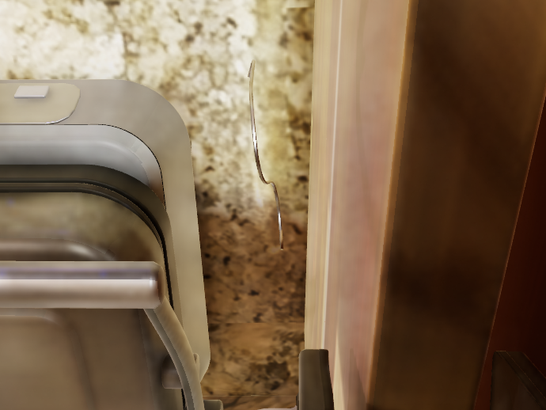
Q1. Measure how far pixel (355,2) and pixel (58,83) are from each other. (in mm)
A1. 299

Q2. How far back from the lens is pixel (219,63), in mm?
A2. 432

Q3. For pixel (191,243) and pixel (101,126), whose distance to the camera is larger?
A3. pixel (191,243)

Q4. Is the camera closer to pixel (151,123) than to pixel (433,385)? Write 1 for yes and 0 for no.
A4. 0

Q5. What's the as-the-crow-flies distance from pixel (191,243) to pixel (151,123), in mm?
A5. 102

Q6. How much distance separates the camera from pixel (355,2), in mm?
A6. 166

Q7. Can you estimate how far pixel (101,126) is from pixel (219,63), in mm?
A7. 94

Q8. Please tell me the depth of pixel (58,83) as seen from the camera. (in mm)
A8. 418

